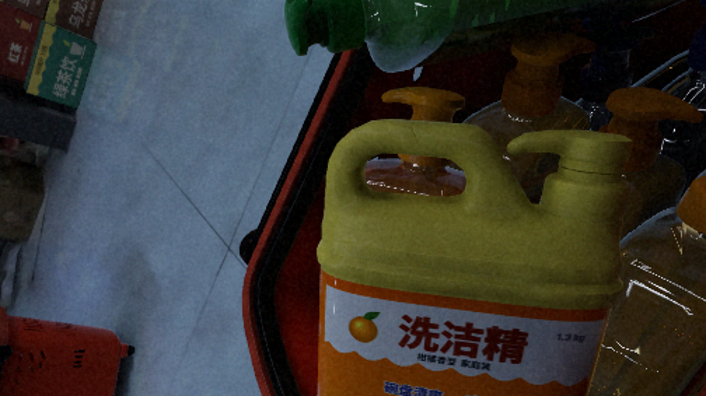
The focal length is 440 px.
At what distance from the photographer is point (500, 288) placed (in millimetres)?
192

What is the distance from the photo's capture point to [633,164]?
0.27 meters

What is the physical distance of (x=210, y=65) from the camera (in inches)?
55.67

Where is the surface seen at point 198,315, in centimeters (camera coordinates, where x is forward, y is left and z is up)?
(115.8, 41.3, -31.6)

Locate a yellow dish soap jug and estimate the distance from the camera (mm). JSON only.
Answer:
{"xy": [453, 318], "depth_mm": 201}

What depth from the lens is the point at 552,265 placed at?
19.0 cm

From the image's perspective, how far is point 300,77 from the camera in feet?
3.45

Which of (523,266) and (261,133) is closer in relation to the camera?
(523,266)

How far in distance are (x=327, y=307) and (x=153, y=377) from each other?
128.7 centimetres

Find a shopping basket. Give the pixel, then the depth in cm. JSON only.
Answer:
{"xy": [39, 379], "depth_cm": 119.7}

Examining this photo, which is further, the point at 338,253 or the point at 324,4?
the point at 324,4

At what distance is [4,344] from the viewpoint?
1129mm

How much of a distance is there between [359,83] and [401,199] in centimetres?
14.4

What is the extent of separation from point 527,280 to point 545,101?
13.7 cm

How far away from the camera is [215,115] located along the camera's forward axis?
132.4 centimetres

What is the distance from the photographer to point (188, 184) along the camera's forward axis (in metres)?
1.36

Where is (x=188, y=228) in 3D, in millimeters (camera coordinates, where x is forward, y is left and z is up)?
(1300, 484, -94)

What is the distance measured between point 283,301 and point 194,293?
3.002 feet

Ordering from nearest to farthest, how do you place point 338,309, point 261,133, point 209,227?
point 338,309
point 261,133
point 209,227
